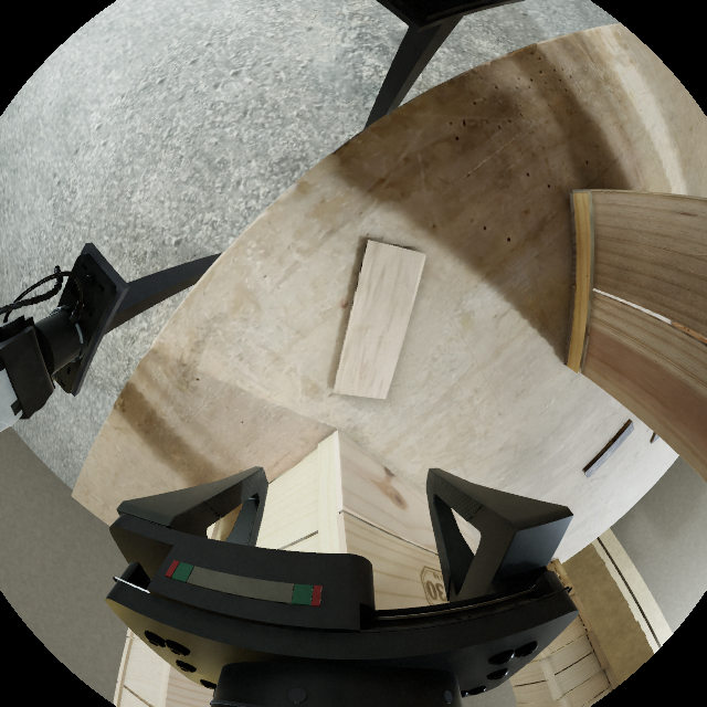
> Where along the depth axis is the wood block located at (384, 266), counting from the camera? Use a full sentence.
From the viewpoint of this photo, the wood block located at (384, 266) is 0.258 meters away.
> Depth to the narrow dark block located at (623, 433), please. Use a full sentence.
Judging by eye, the narrow dark block located at (623, 433) is 0.417 meters from the camera.
> distance from camera to the surface at (371, 477)? Use a full sentence.
The photo places the surface at (371, 477) at a depth of 0.311 meters.
> How far away from the viewer does the surface at (433, 356) sit? Use a full sentence.
The z-distance from the camera to the surface at (433, 356) is 0.308 meters.
> Order the surface at (419, 571) and the surface at (32, 381) by distance to the camera: which is closest? Use a full sentence.
Of the surface at (419, 571) and the surface at (32, 381), the camera is closer to the surface at (32, 381).
> Now find how far the wood block located at (384, 266) is from the narrow dark block located at (623, 433). Use a full sentence.
The direct distance between the narrow dark block located at (623, 433) and the wood block located at (384, 266) works out to 0.619 meters.
> Would you say the surface at (409, 515) is behind the surface at (407, 204), depth-wise, from the camera's view? (Y/N)
Y
